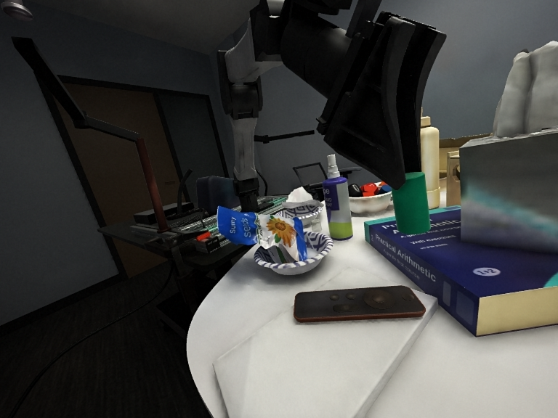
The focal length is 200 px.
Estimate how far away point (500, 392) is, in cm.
14.5
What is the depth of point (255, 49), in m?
0.286
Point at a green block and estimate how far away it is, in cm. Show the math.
Pixel: (414, 189)
Edges: (406, 172), (413, 234)
Size in the image = √((413 − 406)² + (234 − 172)²) = 62 px
Real size ≈ 6.0 cm
Depth = focal length × real size / size in the image = 200 × 6.0 / 62 = 19.4 cm
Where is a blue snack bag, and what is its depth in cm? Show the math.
Pixel: (260, 231)
Edges: (218, 230), (305, 243)
Size in the image = √((305 − 218)² + (243 − 230)²) = 88 px
Real size ≈ 16.3 cm
Depth = focal length × real size / size in the image = 200 × 16.3 / 88 = 37.0 cm
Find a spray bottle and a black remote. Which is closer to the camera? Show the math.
Spray bottle: at (341, 199), depth ≈ 41.0 cm
Black remote: at (386, 300), depth ≈ 22.2 cm
Compare the depths: 22.2 < 41.0
Closer to the camera: black remote
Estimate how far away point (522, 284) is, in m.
0.180
